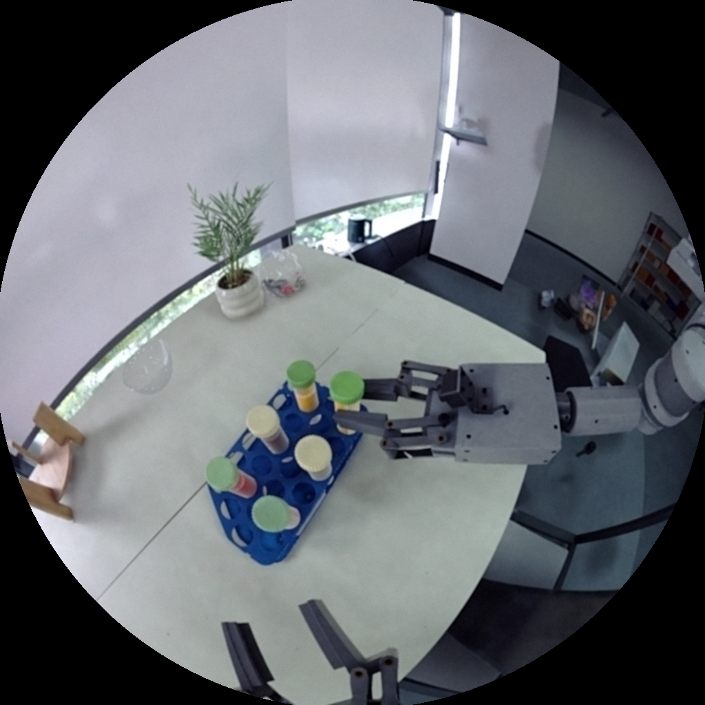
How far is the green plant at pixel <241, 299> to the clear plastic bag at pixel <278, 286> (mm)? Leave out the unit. 115
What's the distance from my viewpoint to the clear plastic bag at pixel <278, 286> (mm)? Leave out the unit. 557
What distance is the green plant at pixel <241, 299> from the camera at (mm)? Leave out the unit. 467
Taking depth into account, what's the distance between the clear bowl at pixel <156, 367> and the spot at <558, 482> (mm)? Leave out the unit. 1773
